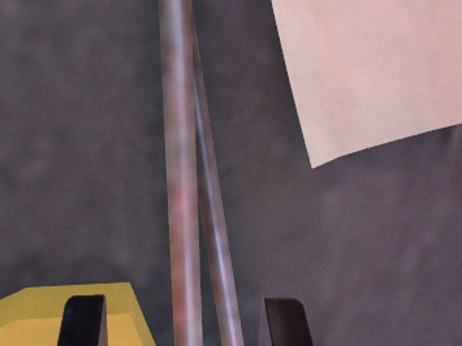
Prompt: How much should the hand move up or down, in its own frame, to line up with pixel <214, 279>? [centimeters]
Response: 2.2 centimeters down

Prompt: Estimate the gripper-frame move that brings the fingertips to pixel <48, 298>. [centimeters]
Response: 3.2 centimeters to the left, 2.6 centimeters down, 3.6 centimeters forward

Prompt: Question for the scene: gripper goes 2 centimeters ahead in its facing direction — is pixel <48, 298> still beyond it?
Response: Yep

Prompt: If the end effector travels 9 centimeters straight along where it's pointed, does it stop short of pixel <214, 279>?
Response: Nope

